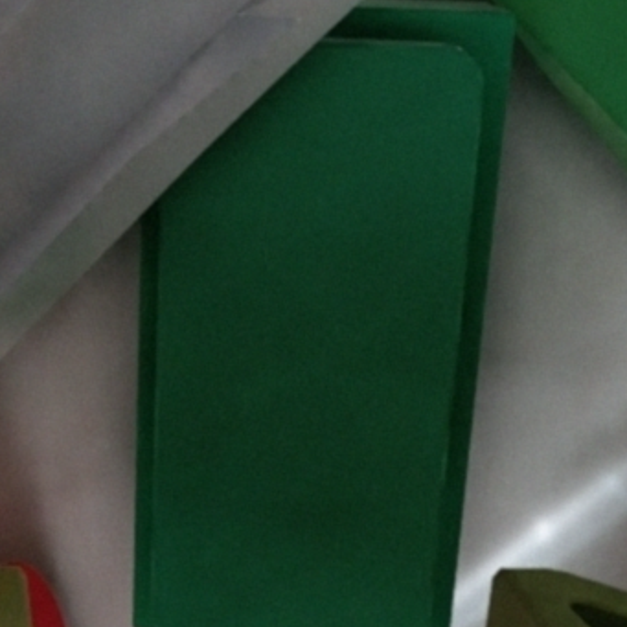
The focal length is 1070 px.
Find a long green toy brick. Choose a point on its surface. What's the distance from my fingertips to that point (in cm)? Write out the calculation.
Where the fingertips would meet: pixel (252, 599), depth ≈ 9.8 cm
Long green toy brick: pixel (372, 298), depth ≈ 9.3 cm
Forward = object depth - fingertip depth = 9.3 - 9.8 = -0.5 cm
Right of the fingertips ≈ 1.0 cm
Down from the fingertips ≈ -2.8 cm
Total distance = sqrt(forward^2 + right^2 + down^2) = sqrt((-0.5)^2 + 1.0^2 + (-2.8)^2) = 3.0 cm
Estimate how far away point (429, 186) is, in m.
0.09
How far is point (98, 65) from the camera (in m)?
0.08
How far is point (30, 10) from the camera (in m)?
0.07
